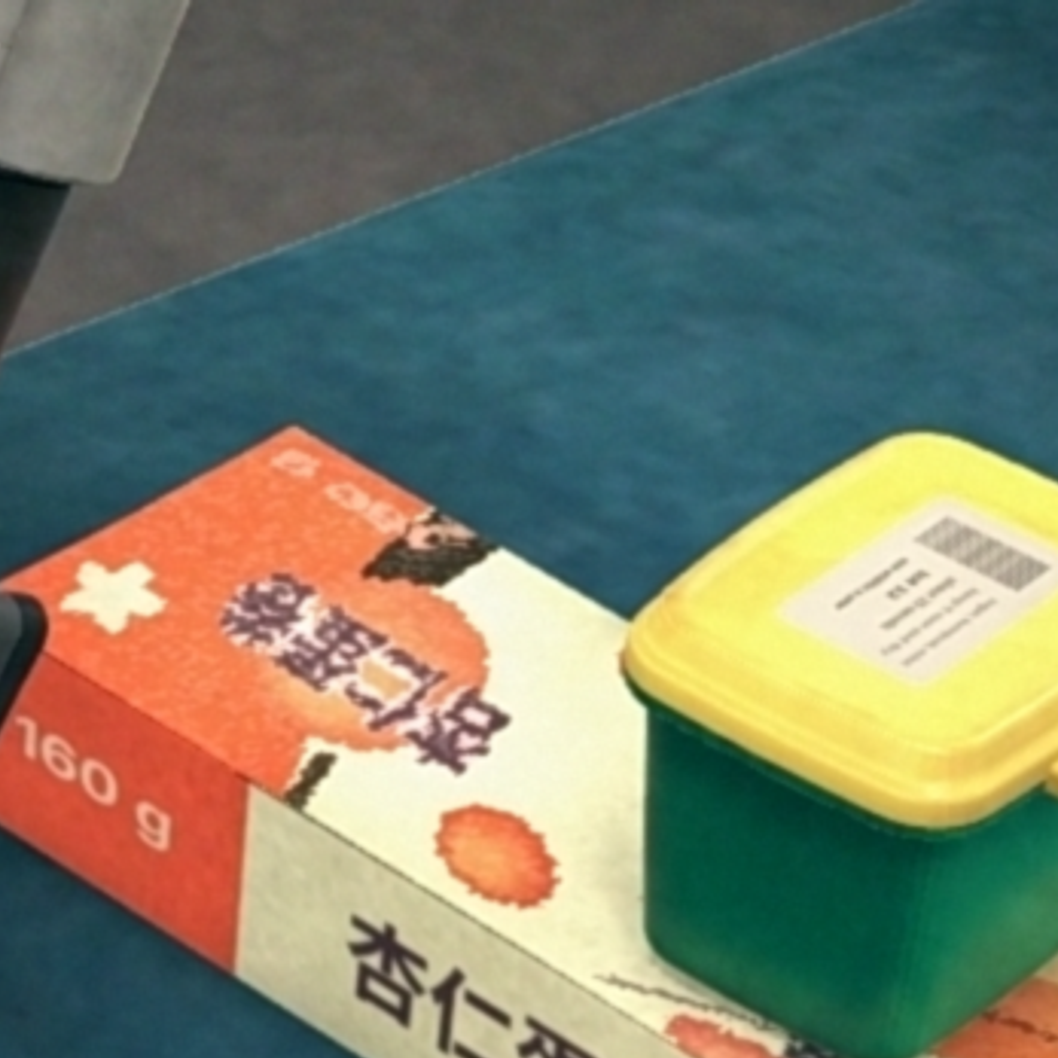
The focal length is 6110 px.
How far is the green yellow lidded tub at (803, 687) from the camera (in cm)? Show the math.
True size ≈ 10.4 cm
Edges: (754, 1014), (1012, 463)
Size in the image = √((1012 − 754)² + (1014 − 463)²) = 608 px
Depth = focal length × true size / size in the image = 6110 × 10.4 / 608 = 104.5 cm
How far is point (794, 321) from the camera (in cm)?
129.7
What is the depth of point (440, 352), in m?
1.282
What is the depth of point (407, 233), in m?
1.321
